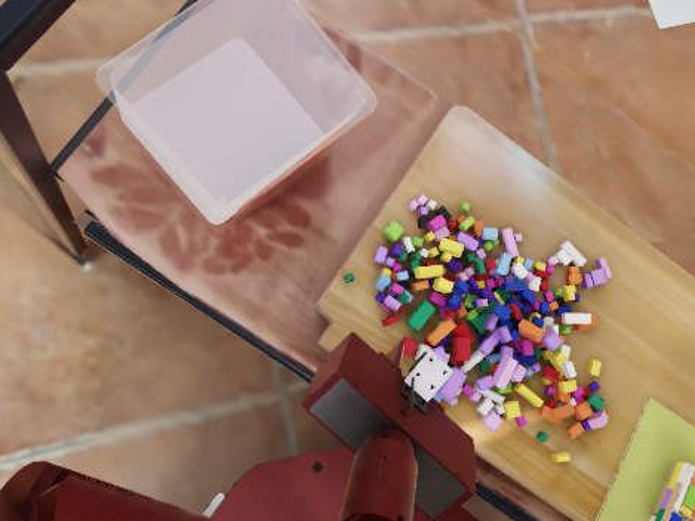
### The translucent plastic storage box at x=212, y=104 or the point at x=393, y=9: which one is farther away from the camera?
the point at x=393, y=9

### Estimate the camera's range to the point at x=569, y=3.
1.457 meters

### Give the depth of the point at x=289, y=271 relative to the camera.
0.755 meters

### distance from camera to the point at x=565, y=61?
1.433 meters

### hey which is further back, the point at x=132, y=142 or the point at x=33, y=225
the point at x=33, y=225

### Give me the range from the camera to the point at x=611, y=293.
0.827 meters

### Measure the translucent plastic storage box at x=212, y=104 to the point at x=132, y=142, straight line.
0.093 meters

